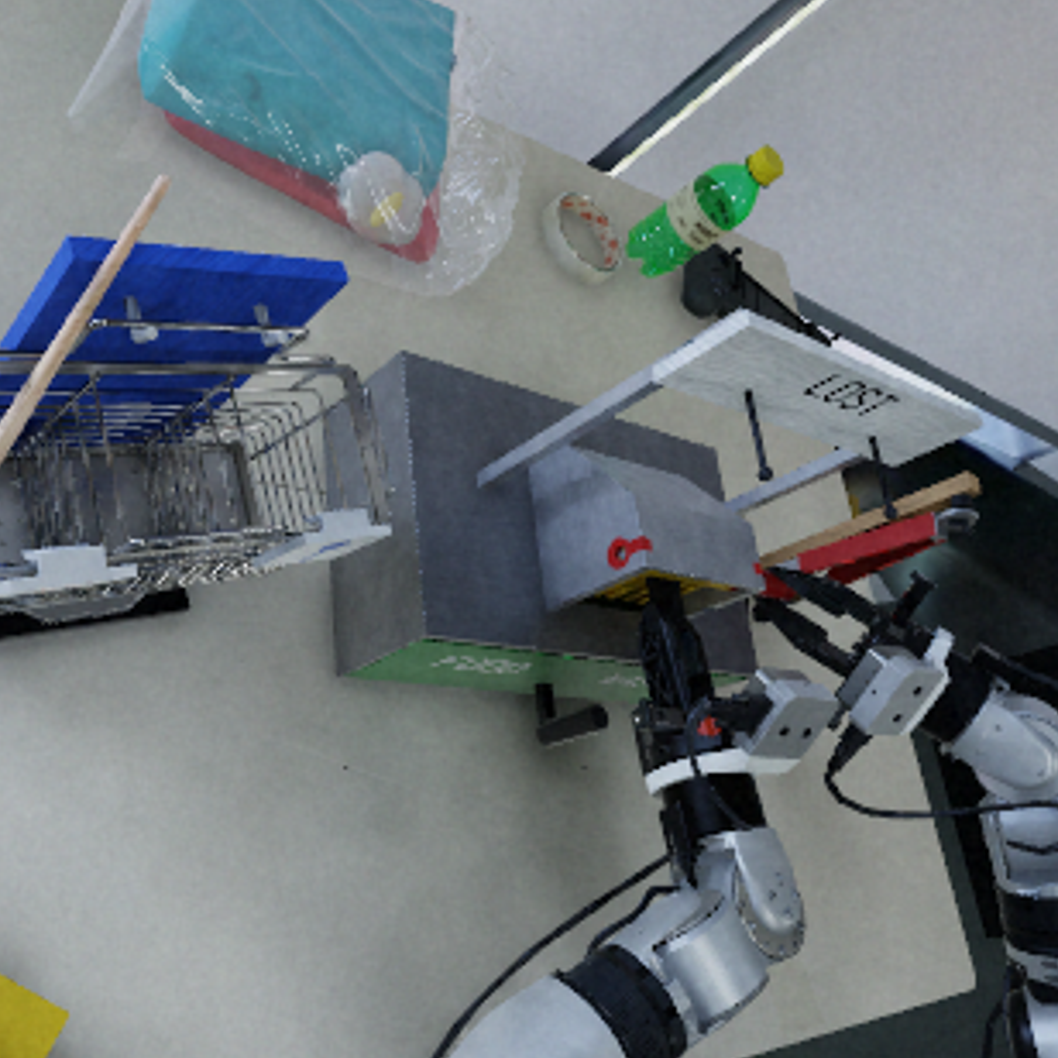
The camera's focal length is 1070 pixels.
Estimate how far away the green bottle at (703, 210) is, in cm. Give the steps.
Actual span ~ 12.8 cm
Opposite edges: (637, 260), (751, 175)
Span in the image = sqrt((751 - 637)**2 + (260 - 175)**2) = 142 px
Distance from the camera = focal length * actual span / span in the image = 1070 * 12.8 / 142 = 96.5 cm
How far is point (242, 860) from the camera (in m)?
0.589
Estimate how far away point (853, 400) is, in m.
0.579
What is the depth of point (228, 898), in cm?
57.7
